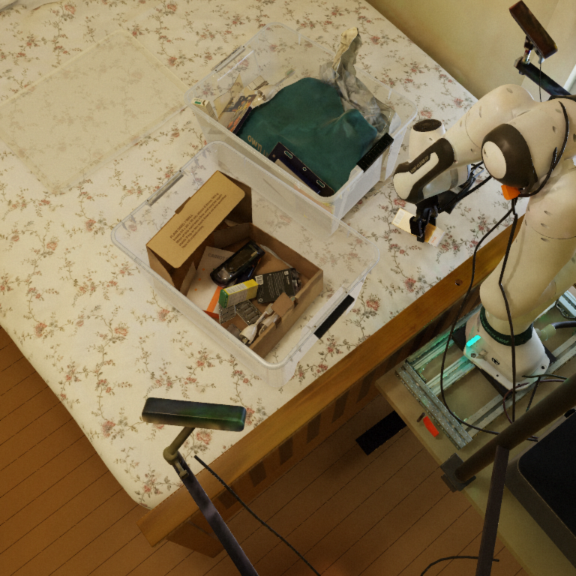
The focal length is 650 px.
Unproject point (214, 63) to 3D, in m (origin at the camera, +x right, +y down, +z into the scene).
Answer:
(-0.238, -0.730, 2.119)

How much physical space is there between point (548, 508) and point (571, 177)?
0.715m

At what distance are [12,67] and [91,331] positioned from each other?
0.986m

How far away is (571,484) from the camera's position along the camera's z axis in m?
1.374

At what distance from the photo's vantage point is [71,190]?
6.341 ft

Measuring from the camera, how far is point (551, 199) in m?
1.123

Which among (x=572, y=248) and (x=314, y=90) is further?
(x=314, y=90)

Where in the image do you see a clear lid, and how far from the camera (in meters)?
(66,112), 2.035 meters

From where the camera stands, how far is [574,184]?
1.106 meters

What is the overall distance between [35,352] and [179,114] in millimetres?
848

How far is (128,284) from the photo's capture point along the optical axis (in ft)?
5.790

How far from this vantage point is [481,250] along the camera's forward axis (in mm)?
1676

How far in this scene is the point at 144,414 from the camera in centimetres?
109.2

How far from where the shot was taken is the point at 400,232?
183.0 centimetres

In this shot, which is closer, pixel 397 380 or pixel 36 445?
pixel 397 380

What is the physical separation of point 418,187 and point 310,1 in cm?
110.7

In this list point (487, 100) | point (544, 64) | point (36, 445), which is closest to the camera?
point (487, 100)

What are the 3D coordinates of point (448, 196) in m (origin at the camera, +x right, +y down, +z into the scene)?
(0.396, -0.225, 1.611)
